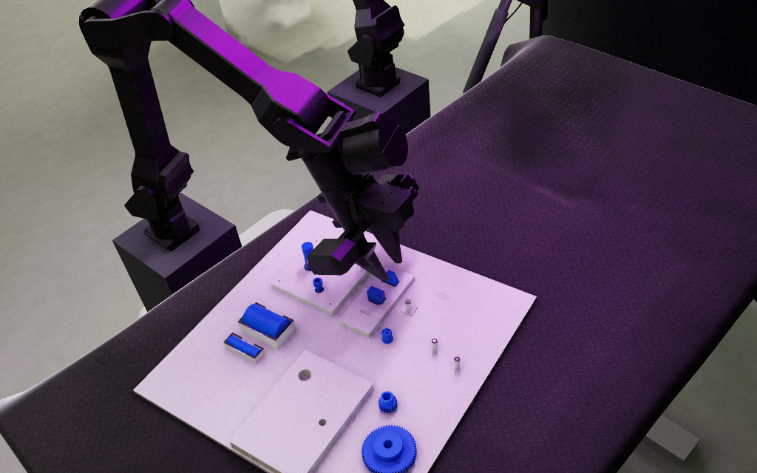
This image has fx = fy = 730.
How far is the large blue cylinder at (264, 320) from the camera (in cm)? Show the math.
Actual size ≈ 5.9 cm
Endpoints: (244, 311), (283, 330)
Size in the image = √((283 − 244)² + (330 − 311)²) = 43 px
Distance from the camera = focal length × actual size / size in the image = 730 × 5.9 / 43 = 100.2 cm
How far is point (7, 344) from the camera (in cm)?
200.6
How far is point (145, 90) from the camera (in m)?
0.942
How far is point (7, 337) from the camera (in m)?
2.025
